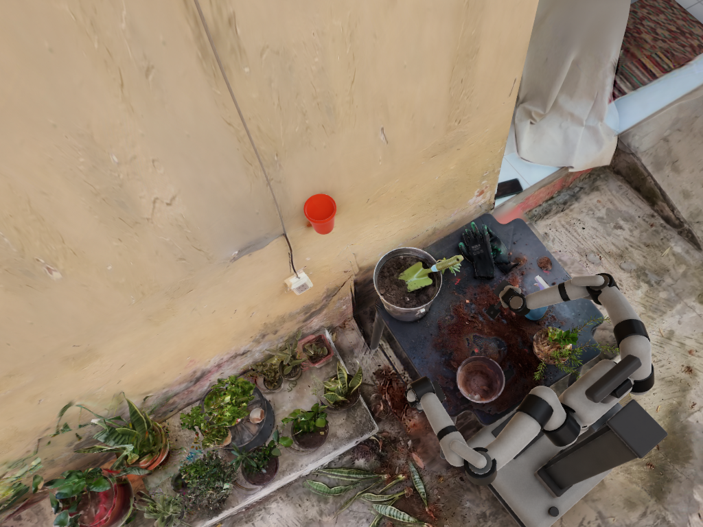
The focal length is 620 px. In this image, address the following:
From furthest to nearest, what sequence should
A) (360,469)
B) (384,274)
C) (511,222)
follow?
1. (360,469)
2. (511,222)
3. (384,274)

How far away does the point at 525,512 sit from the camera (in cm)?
261.5

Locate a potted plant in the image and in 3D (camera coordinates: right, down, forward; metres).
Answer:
(226, 405), at (-0.489, 0.556, 2.424)

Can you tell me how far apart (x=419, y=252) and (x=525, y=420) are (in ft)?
2.71

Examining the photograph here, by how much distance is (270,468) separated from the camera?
2783 mm

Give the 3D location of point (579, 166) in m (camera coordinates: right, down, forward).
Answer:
(1.161, -0.495, 3.169)

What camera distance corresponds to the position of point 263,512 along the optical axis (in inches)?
113.60

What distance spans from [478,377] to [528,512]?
0.73 meters

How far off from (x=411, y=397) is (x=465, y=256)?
0.85m

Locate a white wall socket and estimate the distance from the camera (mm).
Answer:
(302, 281), 2523 mm

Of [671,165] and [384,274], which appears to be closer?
[384,274]

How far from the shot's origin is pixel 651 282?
320.3cm

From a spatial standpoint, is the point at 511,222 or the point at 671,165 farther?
the point at 671,165

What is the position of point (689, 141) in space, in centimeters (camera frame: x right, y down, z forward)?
(180.8, -65.5, 332.3)

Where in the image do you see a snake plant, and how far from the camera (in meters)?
(137, 444), 2.650 meters

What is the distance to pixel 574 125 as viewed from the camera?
10.733 feet

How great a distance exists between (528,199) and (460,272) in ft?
3.23

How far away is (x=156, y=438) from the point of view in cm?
281.5

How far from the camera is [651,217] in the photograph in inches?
131.51

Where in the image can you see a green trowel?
(420, 280)

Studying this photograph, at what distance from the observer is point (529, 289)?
247.7cm
